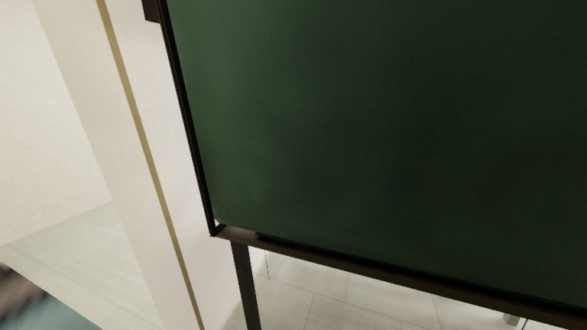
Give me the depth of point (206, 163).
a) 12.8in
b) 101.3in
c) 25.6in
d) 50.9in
c)
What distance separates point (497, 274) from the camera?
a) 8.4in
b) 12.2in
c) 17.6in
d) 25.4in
c)
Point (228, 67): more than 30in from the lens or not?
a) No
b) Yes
a)
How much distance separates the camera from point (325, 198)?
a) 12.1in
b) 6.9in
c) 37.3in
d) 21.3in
d)
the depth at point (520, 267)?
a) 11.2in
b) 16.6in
b)
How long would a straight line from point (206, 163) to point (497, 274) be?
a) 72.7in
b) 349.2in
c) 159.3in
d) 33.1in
d)
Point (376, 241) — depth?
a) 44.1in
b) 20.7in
b)
